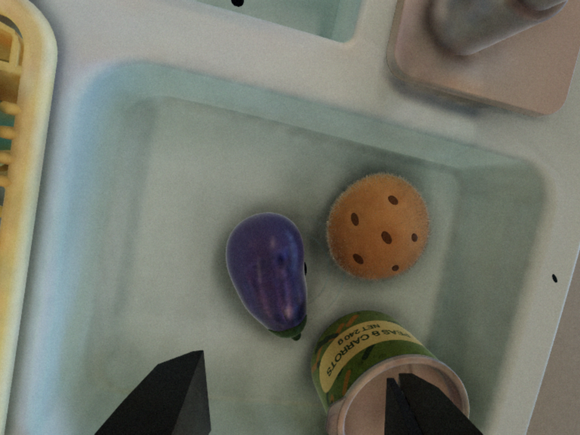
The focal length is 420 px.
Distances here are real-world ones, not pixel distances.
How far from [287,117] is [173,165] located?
0.208 feet

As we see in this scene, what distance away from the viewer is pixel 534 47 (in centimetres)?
17.0

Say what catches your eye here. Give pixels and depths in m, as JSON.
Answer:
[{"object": "purple eggplant", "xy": [269, 273], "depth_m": 0.193}, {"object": "green can", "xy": [331, 372], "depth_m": 0.207}, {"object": "yellow dish rack", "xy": [1, 59], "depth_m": 0.173}, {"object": "orange-brown cookie", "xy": [377, 209], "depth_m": 0.205}]

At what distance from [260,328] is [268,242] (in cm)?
6.9

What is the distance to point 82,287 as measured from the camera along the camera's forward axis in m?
0.191

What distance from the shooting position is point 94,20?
148 mm

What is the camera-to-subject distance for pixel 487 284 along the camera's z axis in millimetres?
219

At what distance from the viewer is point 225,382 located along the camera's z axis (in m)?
0.238

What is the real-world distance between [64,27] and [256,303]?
134 mm

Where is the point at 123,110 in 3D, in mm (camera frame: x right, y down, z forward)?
(-75, -48, 194)

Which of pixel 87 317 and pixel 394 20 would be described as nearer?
pixel 394 20

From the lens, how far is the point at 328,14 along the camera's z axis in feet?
0.645

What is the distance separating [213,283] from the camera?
229mm

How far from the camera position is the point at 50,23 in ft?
0.478

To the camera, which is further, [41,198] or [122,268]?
[122,268]

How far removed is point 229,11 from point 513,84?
0.118 meters

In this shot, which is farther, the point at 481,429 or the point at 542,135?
the point at 481,429

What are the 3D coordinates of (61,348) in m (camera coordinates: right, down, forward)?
(-0.096, 0.055, 0.182)
